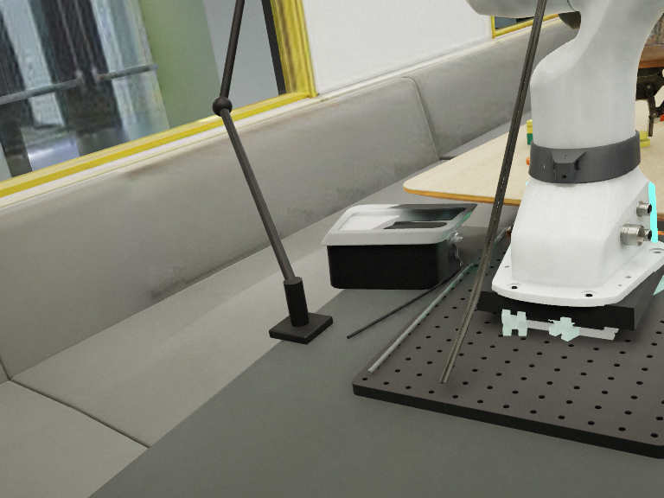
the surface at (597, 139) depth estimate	29.8 inches
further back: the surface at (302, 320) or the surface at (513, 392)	the surface at (302, 320)
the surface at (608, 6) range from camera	27.4 inches
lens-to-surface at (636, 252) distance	31.2 inches
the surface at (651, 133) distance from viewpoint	53.5 inches
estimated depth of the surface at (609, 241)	29.0 inches
